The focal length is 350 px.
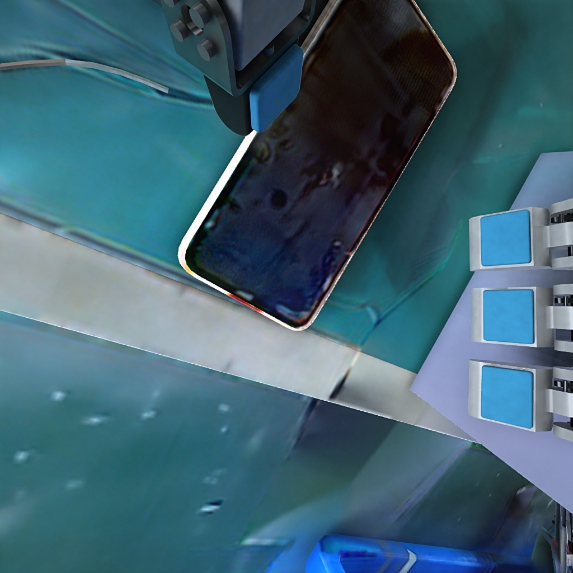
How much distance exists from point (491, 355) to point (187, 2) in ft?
0.730

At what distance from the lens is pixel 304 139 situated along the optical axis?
155mm

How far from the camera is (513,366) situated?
14.4 cm

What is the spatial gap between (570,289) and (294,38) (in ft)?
0.439

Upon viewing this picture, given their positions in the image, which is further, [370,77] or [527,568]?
[527,568]

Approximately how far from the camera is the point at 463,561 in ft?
1.123

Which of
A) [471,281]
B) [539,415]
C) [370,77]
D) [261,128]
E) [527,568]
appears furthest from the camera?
[527,568]

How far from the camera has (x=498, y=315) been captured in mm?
148

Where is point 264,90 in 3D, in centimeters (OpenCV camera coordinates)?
(-0.6, -5.4, 9.6)

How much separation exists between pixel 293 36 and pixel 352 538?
33.0 cm

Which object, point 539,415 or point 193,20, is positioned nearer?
point 193,20

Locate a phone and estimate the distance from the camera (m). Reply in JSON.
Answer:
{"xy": [290, 270], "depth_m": 0.166}

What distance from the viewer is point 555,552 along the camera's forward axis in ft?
1.070

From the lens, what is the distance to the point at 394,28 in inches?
6.35

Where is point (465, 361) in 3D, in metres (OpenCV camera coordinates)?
(0.113, 0.047, 0.221)

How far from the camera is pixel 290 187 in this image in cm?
15.7

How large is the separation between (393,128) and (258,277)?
0.328ft

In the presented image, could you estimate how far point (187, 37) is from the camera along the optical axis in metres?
0.082
